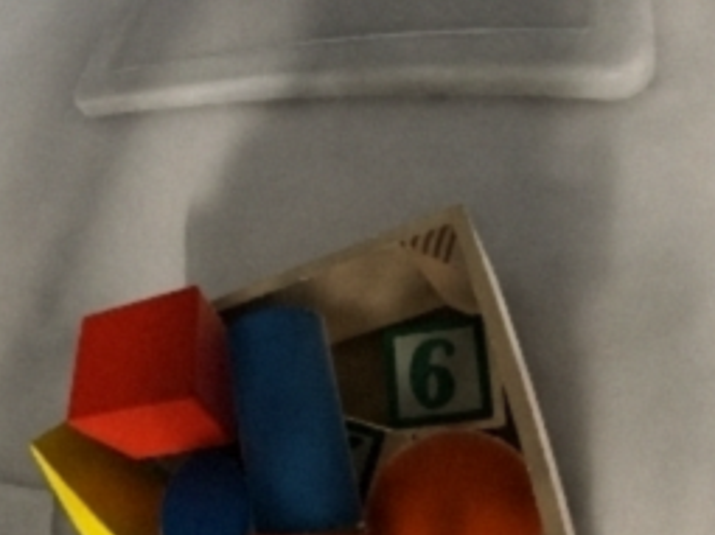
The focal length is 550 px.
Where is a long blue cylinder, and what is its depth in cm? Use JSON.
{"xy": [312, 466], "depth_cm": 12.9}
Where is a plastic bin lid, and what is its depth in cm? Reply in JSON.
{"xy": [250, 4], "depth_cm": 28.1}
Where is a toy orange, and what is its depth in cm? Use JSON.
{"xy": [416, 511], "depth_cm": 12.2}
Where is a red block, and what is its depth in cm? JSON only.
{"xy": [166, 354], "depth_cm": 13.2}
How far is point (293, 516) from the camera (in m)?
0.124
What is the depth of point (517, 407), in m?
0.114
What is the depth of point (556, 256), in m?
0.181
